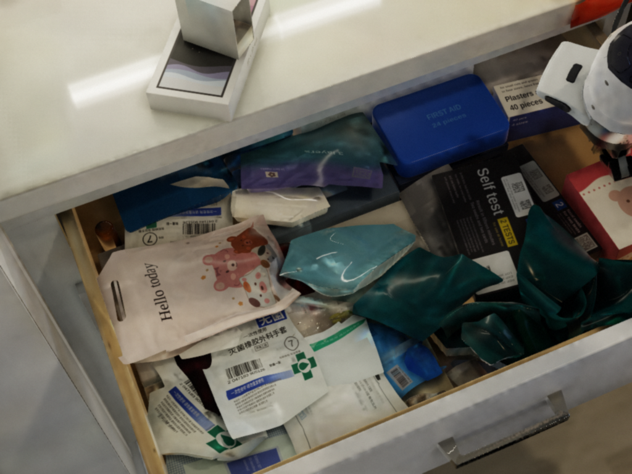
how far away is the dark green plastic packet at <555, 282> from the camera in this shot
Give it in feet.
3.6
The white box at <189, 84> is how far from the camera, in feet?
3.6
Report the depth value at the green purple packet at <317, 154>. Give it in feet.
4.0
camera to the spot at pixel <190, 353> distance pls
Give it in feet.
3.6
does the spot at pixel <369, 220> exceed 7 ft in distance from the camera
no
